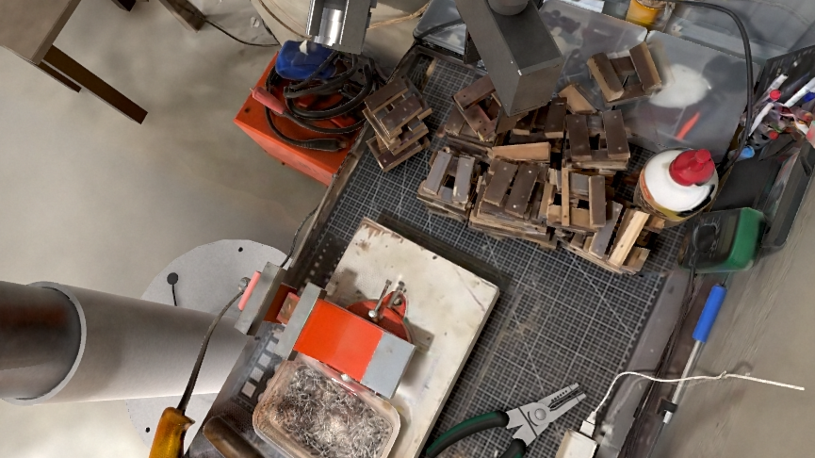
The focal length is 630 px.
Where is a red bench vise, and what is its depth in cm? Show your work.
Location: (357, 354)
Edge pixels: (296, 303), (414, 350)
Apparent span = √((414 - 296)² + (350 - 303)²) = 127 px
Physical span ≈ 14.2 cm
Depth = focal length × physical span / apparent span = 630 × 14.2 / 127 = 70.4 cm
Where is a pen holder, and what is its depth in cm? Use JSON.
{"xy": [768, 122], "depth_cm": 74.6}
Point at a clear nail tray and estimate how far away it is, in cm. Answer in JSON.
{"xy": [347, 424], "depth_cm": 76.3}
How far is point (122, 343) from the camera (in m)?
0.895
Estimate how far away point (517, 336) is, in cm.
82.3
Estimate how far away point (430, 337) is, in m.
0.777
